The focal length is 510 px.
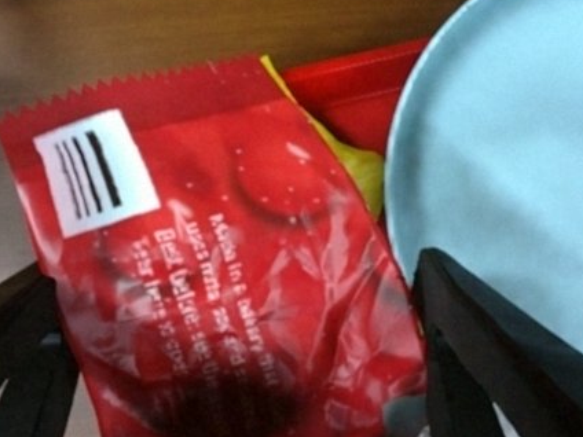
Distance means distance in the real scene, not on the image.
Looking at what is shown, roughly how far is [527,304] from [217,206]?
6.68 inches

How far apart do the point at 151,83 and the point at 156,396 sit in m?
0.05

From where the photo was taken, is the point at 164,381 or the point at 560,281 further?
the point at 560,281

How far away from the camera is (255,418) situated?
0.284 ft

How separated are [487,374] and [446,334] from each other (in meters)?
0.01

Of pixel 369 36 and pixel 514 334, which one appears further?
pixel 369 36

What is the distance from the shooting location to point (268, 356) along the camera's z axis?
0.279 ft

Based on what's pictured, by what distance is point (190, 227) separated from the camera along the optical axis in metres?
0.08

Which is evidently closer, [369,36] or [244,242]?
[244,242]

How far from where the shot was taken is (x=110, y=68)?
0.720ft

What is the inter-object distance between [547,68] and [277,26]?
0.380 ft

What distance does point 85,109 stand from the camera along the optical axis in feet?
0.26

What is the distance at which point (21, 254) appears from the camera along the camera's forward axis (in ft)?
0.71

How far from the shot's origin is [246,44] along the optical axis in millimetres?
222

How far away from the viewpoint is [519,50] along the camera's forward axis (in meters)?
0.20

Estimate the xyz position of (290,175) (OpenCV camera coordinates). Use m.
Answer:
(0.000, -0.008, 0.086)

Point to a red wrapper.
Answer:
(248, 232)

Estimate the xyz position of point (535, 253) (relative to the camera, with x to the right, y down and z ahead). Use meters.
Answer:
(0.098, 0.013, 0.210)
